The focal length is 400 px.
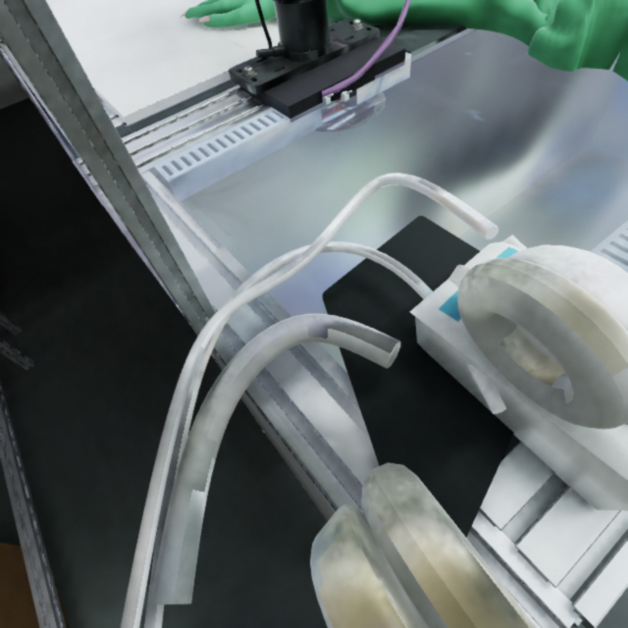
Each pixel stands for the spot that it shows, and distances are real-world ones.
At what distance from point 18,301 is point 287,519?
4.742 ft

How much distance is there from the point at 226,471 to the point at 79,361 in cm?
72.2

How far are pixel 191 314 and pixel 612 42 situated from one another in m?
0.511

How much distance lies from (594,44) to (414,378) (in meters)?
0.442

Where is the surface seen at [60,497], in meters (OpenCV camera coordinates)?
(-0.743, 0.539, 1.169)

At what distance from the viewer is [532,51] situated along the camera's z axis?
0.471 meters

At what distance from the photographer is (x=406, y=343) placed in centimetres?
26.7

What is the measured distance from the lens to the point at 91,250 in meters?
1.801

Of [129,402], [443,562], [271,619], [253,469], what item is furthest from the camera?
[129,402]

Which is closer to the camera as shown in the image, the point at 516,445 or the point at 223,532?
the point at 516,445

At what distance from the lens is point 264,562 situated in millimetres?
1010

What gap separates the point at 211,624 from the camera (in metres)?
0.950

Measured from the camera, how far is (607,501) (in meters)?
0.187

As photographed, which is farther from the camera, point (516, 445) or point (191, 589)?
point (516, 445)

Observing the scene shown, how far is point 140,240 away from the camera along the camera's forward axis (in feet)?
0.737

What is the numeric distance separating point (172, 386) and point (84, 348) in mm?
413

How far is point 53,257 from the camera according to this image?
180.5 centimetres

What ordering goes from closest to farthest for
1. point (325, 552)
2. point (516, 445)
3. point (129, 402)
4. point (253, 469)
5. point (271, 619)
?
point (325, 552), point (516, 445), point (271, 619), point (253, 469), point (129, 402)

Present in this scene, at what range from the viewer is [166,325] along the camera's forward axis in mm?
1497

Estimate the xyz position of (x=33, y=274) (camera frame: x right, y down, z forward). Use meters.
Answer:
(-1.234, -0.175, 1.756)

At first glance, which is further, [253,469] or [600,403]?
[253,469]

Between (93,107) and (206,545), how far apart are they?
113.7cm

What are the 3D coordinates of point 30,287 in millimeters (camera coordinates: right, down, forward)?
(-1214, -116, 1710)
